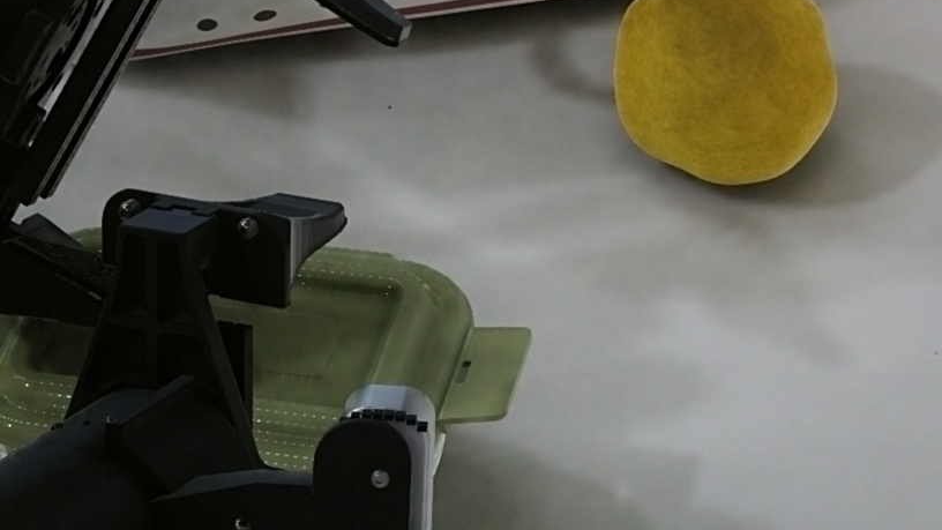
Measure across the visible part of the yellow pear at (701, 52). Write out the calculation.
Physical size ≈ 7.3 cm
Opposite edges: (631, 4), (820, 135)
Apparent size = √((820 - 631)² + (135 - 4)²) = 230 px
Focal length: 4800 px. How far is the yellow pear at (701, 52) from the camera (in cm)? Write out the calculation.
Distance from the camera = focal length × physical size / apparent size = 4800 × 7.3 / 230 = 152.3 cm
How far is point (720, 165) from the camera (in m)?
1.531
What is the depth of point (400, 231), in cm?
153.8
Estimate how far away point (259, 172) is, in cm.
156.4
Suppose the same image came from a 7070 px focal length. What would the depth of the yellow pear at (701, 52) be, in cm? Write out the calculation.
Distance from the camera = focal length × physical size / apparent size = 7070 × 7.3 / 230 = 224.4 cm
